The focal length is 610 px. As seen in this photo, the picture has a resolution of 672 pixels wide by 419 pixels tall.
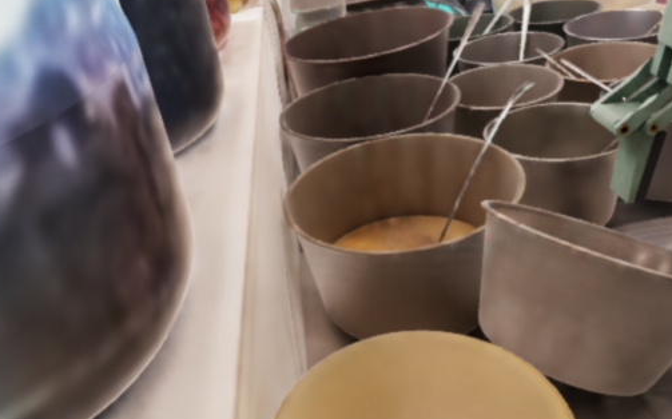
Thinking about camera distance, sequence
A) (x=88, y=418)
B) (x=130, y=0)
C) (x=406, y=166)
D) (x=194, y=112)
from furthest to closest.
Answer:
(x=406, y=166) → (x=194, y=112) → (x=130, y=0) → (x=88, y=418)

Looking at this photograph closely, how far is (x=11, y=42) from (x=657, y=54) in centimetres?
37.1

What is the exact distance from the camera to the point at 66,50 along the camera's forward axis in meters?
0.17

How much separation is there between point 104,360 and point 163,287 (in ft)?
0.12

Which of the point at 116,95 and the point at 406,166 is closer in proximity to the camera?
the point at 116,95

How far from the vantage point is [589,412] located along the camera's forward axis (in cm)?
39.4

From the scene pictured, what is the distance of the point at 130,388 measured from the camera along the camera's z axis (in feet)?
0.71

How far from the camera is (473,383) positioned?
23.5 centimetres

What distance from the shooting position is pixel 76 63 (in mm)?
175

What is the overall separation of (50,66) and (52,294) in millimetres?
64

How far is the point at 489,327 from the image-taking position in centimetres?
38.1

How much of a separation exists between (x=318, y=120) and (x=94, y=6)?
22.50 inches

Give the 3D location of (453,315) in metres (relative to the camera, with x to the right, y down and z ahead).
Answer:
(0.091, 0.083, 0.481)

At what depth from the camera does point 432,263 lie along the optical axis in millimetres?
442

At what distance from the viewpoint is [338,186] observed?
592 millimetres

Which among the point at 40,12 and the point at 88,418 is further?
the point at 88,418

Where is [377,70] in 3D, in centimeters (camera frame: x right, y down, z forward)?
(4.9, -17.0, 76.2)
